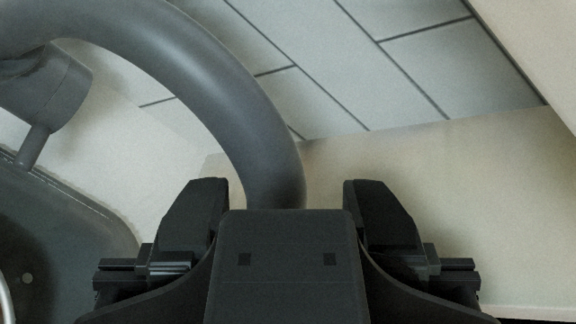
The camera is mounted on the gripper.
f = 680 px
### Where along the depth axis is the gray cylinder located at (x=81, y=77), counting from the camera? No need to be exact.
Estimated at 0.26 metres.

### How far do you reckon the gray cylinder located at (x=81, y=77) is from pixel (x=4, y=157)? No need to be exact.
That's roughly 0.05 metres.

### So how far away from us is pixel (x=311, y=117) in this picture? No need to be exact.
Looks like 0.28 metres.

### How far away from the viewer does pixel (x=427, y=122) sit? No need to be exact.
The camera is 0.26 metres from pixel (x=427, y=122).

